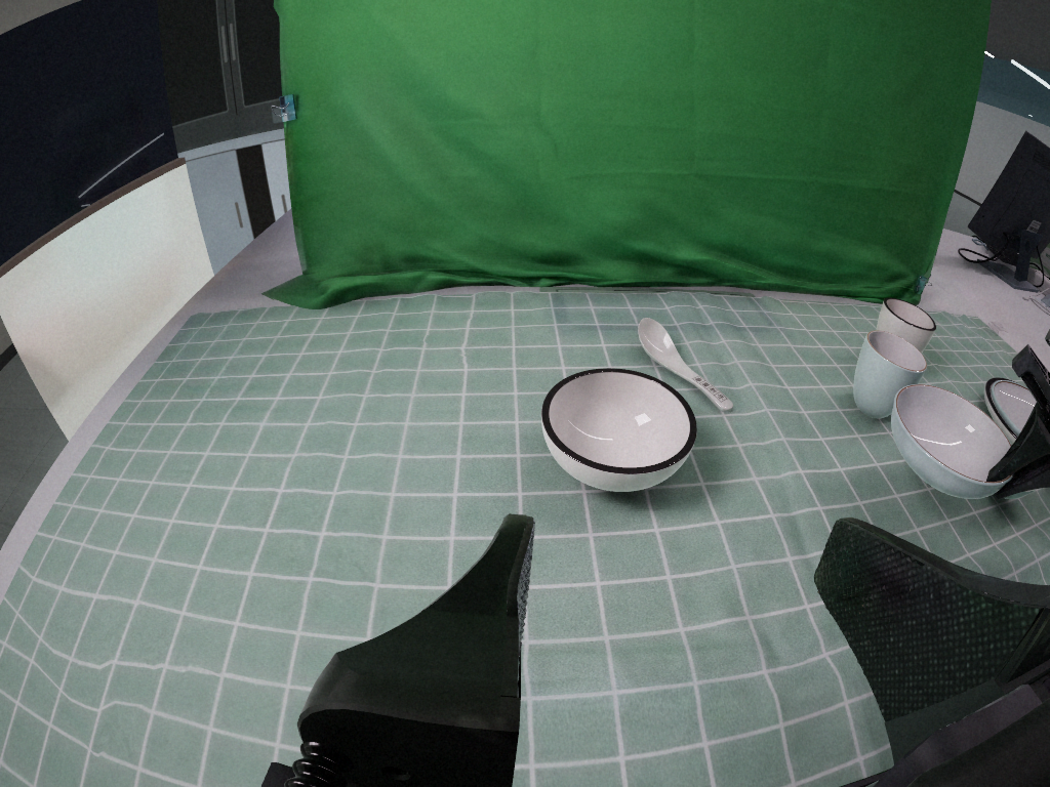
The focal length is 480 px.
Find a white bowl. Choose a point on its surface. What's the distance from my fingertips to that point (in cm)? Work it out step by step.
Where the fingertips would meet: pixel (695, 550), depth: about 11.2 cm
White bowl: pixel (591, 444), depth: about 37.3 cm
Ahead = object depth - fingertip depth = 37.3 - 11.2 = 26.1 cm
Right of the fingertips: about 0.9 cm
Down from the fingertips: about 0.0 cm
Distance = sqrt(ahead^2 + right^2 + down^2) = sqrt(26.1^2 + 0.9^2 + 0.0^2) = 26.1 cm
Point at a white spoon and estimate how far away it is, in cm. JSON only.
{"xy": [651, 336], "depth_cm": 48.7}
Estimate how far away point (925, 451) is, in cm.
25.7
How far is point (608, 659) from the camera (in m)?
0.242
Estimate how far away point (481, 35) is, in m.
0.421
